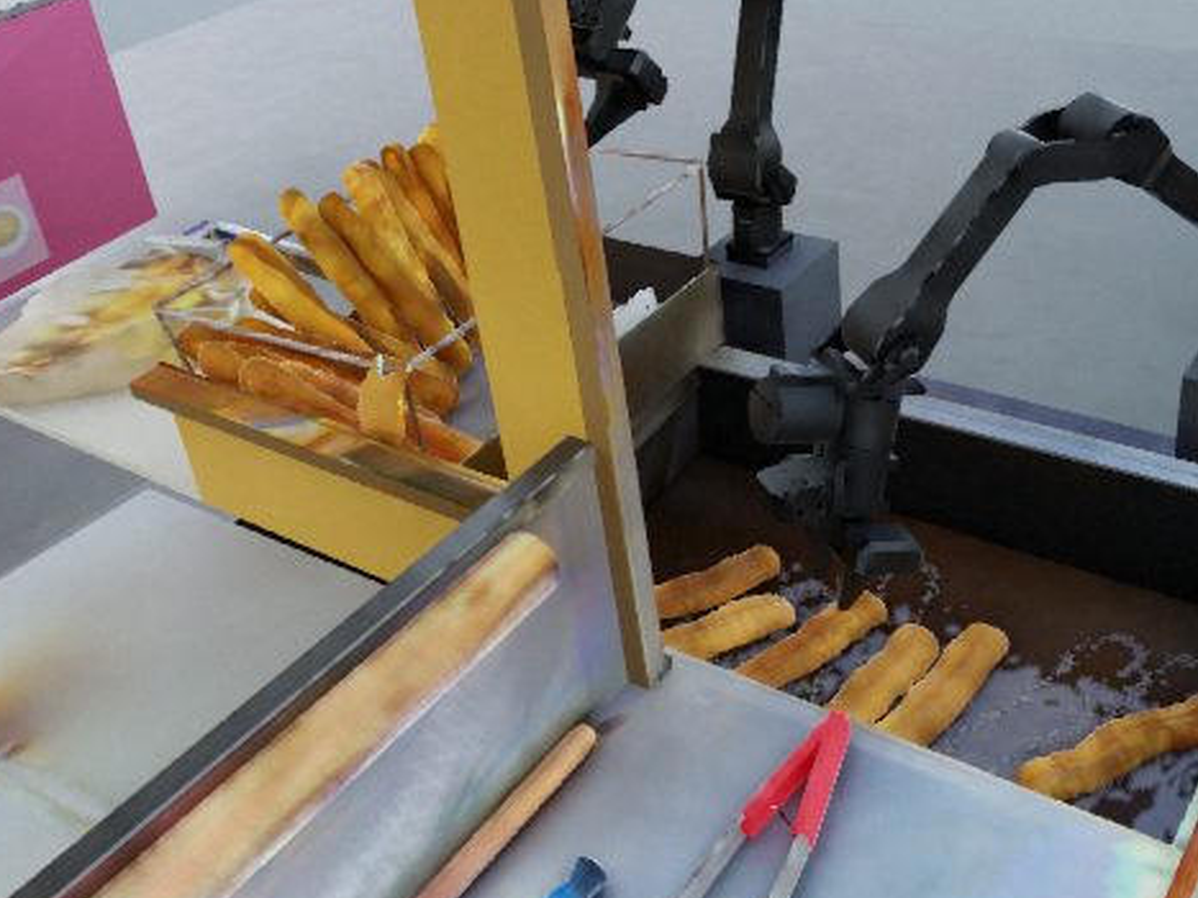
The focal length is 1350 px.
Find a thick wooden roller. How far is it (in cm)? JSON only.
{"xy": [237, 824], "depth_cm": 71.0}
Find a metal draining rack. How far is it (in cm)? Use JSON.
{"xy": [691, 321], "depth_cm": 147.8}
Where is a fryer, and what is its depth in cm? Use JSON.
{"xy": [1163, 545], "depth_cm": 127.4}
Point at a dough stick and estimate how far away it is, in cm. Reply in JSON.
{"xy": [1104, 758], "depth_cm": 113.1}
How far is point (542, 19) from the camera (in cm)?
80.9
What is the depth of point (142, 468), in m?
1.431
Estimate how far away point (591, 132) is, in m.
1.252
